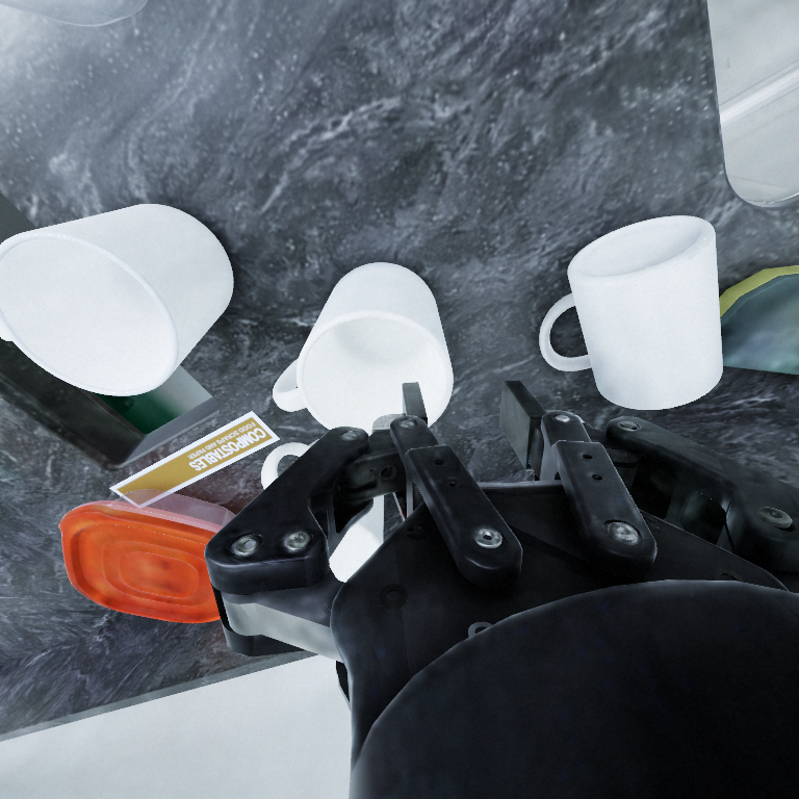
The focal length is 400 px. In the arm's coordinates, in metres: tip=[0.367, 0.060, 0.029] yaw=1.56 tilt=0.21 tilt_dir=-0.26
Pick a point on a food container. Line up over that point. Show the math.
Food container: pixel (184, 510)
Going straight down, the gripper lands at: (441, 303)
Offset right in the image ≈ -0.222 m
Offset up in the image ≈ -0.182 m
Image right, in the arm's axes = (cos(yaw), sin(yaw)) = (cos(1.56), sin(1.56)) = (0.011, 1.000)
Image up, in the arm's axes = (-sin(yaw), cos(yaw)) = (-1.000, 0.011)
Move = offset right · image right + offset up · image up = -0.222 · (0.011, 1.000) + (-0.182) · (-1.000, 0.011) = (0.180, -0.224) m
Target = tip + move = (0.367, 0.060) + (0.180, -0.224) = (0.547, -0.164) m
Length of the move = √(0.180² + (-0.224)²) = 0.287 m
Already lined up (within 0.02 m)? 0.287 ≥ 0.02, so no
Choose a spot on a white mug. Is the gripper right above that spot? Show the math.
White mug: pixel (76, 281)
Going straight down, the gripper lands at: (441, 303)
Offset right in the image ≈ -0.202 m
Offset up in the image ≈ 0.031 m
Image right, in the arm's axes = (cos(yaw), sin(yaw)) = (cos(1.56), sin(1.56)) = (0.011, 1.000)
Image up, in the arm's axes = (-sin(yaw), cos(yaw)) = (-1.000, 0.011)
Move = offset right · image right + offset up · image up = -0.202 · (0.011, 1.000) + 0.031 · (-1.000, 0.011) = (-0.033, -0.202) m
Target = tip + move = (0.367, 0.060) + (-0.033, -0.202) = (0.334, -0.142) m
Length of the move = √((-0.033)² + (-0.202)²) = 0.205 m
Lined up (within 0.02 m)? 0.205 ≥ 0.02, so no
